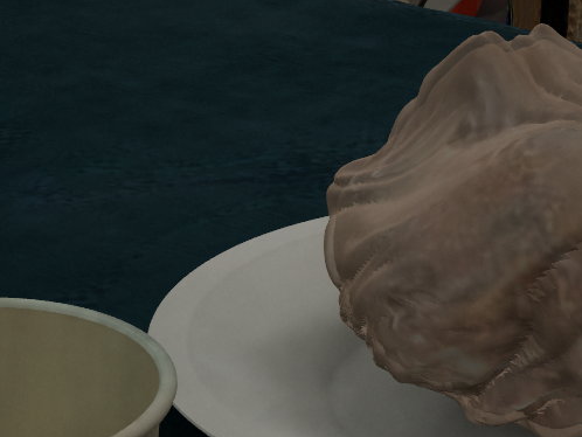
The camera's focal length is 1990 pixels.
At what distance from the camera does the spot at pixel (254, 402) appear?
Somewhere near 483 mm.
Distance of the spot at pixel (389, 376) from camera < 1000 mm? Reply YES or NO.
YES
Quick check: how far is the spot at pixel (291, 339) from the spot at pixel (212, 370)?
My estimate is 45 mm.
